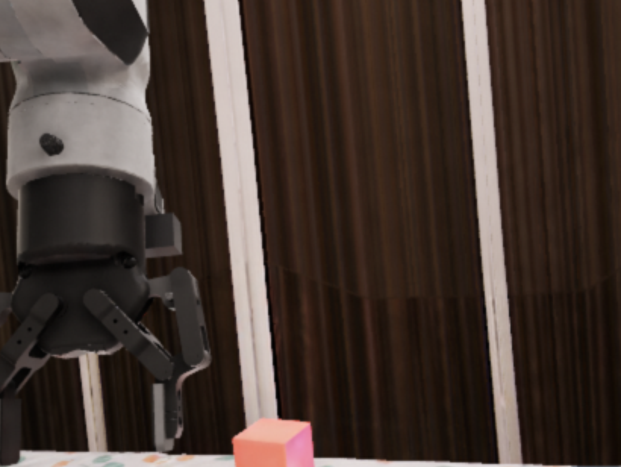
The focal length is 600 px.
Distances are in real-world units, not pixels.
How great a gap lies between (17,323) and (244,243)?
53.5 centimetres

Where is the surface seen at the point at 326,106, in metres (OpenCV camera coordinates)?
(0.027, -0.216, 1.048)

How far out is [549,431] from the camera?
111.3cm

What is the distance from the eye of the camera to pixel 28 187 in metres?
0.35

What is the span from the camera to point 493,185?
3.846ft

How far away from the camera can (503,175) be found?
45.64 inches

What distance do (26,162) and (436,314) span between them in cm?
90.9

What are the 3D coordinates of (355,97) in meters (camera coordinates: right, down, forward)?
(0.078, -0.236, 1.070)

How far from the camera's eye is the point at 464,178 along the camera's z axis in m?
1.17

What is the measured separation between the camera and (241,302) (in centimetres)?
99.5

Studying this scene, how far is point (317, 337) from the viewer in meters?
1.03

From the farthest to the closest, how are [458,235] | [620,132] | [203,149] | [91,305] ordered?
[458,235] → [203,149] → [620,132] → [91,305]

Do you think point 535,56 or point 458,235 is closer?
point 535,56

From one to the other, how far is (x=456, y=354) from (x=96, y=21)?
0.99 meters

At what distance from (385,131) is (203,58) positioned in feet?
1.11

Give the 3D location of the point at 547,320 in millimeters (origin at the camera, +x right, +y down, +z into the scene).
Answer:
(426, 158, 1086)

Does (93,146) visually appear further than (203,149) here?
No

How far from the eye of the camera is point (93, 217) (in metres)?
0.35

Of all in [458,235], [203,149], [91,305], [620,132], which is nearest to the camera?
[91,305]

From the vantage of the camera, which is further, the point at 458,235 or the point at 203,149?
the point at 458,235

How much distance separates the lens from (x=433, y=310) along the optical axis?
113.7 centimetres

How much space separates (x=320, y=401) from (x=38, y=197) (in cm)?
76.5

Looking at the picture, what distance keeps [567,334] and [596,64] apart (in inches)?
17.44
